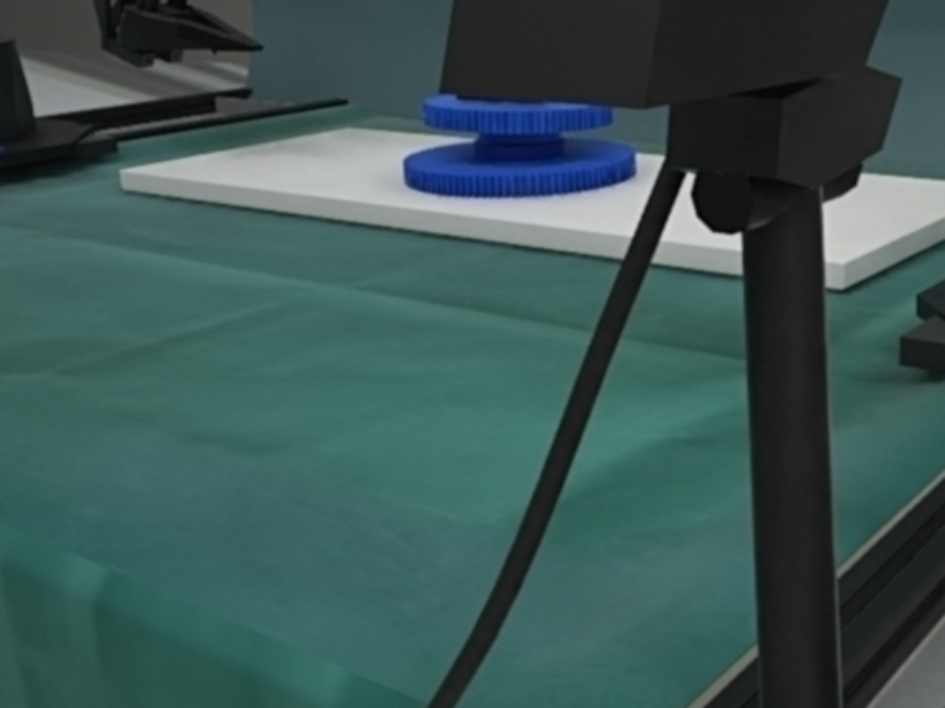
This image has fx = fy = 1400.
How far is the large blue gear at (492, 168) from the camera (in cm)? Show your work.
True size ≈ 14.6 cm
Opposite edges: (403, 172), (636, 163)
Apparent size = √((636 − 403)² + (172 − 163)²) = 233 px
Depth = focal length × true size / apparent size = 1400 × 14.6 / 233 = 87.7 cm
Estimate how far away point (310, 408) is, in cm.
53.6
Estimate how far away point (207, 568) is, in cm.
40.5
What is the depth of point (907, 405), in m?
0.505
